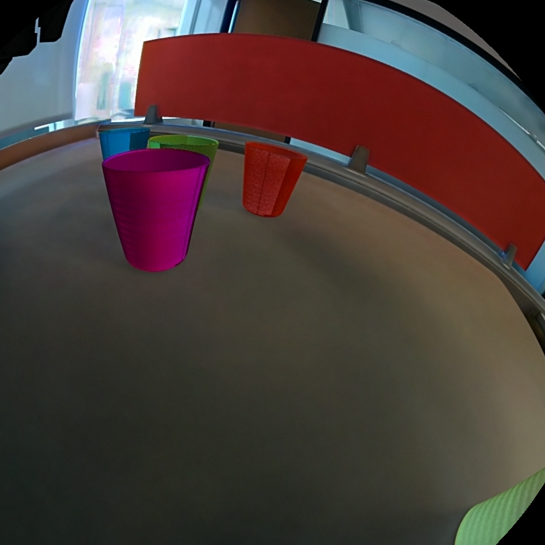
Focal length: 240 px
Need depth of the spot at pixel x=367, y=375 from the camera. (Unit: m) 0.147 metres.
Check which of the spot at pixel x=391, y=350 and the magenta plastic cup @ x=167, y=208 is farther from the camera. The spot at pixel x=391, y=350.
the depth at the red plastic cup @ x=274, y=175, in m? 0.251 metres.
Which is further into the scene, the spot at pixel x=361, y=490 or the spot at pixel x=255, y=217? The spot at pixel x=255, y=217.
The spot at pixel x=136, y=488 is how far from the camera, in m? 0.061 metres.
